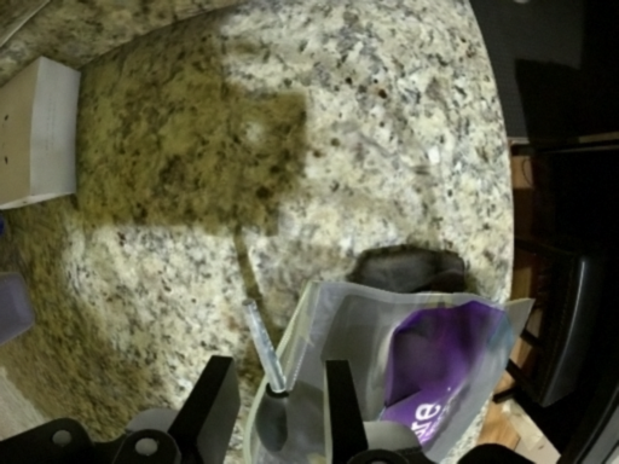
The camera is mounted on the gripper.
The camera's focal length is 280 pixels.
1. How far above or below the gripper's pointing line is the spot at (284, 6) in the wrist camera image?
Offset is 18.6 centimetres up.
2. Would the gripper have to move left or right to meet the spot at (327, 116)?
Easy: right.
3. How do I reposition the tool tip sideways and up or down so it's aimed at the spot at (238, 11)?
3.7 centimetres left and 18.6 centimetres up should do it.
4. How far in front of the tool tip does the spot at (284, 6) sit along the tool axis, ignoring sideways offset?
Looks like 7.7 centimetres.
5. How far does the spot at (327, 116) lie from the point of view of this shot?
14.8 centimetres.
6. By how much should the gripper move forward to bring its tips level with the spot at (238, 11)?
7.8 centimetres.
